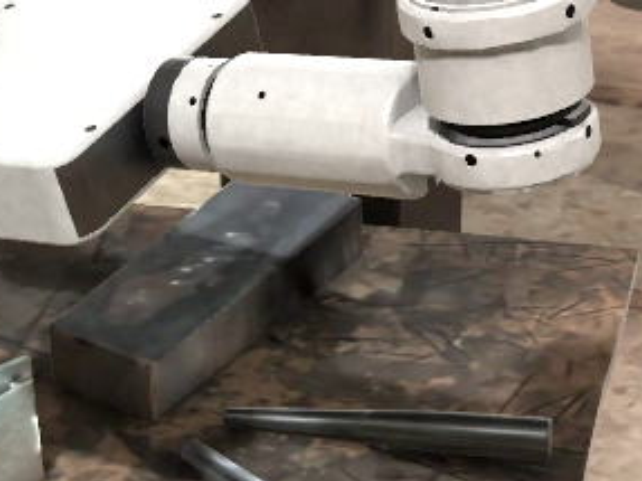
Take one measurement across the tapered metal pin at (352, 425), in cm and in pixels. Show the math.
Actual span ≈ 17.5 cm
Edge pixels: (223, 417), (552, 439)
Apparent span = √((552 − 223)² + (439 − 417)²) = 330 px
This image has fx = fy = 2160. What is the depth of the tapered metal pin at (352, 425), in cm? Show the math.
Depth = focal length × actual span / apparent span = 2160 × 17.5 / 330 = 114.5 cm
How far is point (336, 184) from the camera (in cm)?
86.0
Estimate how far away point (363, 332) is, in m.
1.232
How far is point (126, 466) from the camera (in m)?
1.125
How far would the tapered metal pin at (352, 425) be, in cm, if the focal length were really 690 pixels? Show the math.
Depth = focal length × actual span / apparent span = 690 × 17.5 / 330 = 36.6 cm
